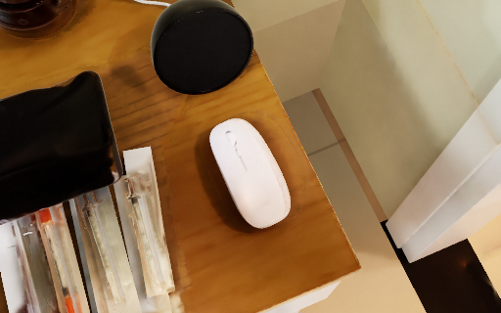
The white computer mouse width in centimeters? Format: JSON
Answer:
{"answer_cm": 5.3}
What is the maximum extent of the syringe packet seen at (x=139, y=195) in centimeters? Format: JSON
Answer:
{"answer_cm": 14.6}
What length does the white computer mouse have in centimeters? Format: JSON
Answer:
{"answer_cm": 11.3}
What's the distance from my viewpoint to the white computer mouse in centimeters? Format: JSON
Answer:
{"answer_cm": 73.9}
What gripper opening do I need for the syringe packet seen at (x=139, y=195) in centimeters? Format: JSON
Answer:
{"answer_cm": 2.8}
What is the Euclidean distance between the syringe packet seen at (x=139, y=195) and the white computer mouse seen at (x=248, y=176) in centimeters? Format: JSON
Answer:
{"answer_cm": 10.4}
